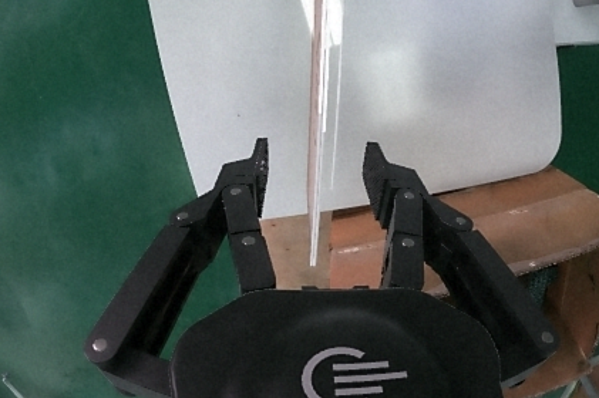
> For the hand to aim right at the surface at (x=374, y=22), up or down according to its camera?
up
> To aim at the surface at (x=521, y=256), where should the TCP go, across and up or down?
right 22.5 cm; down 14.4 cm
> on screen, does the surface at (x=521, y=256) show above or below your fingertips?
below
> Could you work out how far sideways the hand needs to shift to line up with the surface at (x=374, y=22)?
right 9.4 cm
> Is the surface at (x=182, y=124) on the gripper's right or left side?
left
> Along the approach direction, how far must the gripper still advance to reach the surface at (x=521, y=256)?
approx. 5.0 cm
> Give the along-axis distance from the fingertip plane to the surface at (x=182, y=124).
approx. 30.2 cm
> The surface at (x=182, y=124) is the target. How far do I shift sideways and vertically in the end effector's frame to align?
left 18.2 cm; down 10.8 cm
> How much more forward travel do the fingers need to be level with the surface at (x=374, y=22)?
approx. 29.6 cm
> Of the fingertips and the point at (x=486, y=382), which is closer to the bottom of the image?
the point at (x=486, y=382)
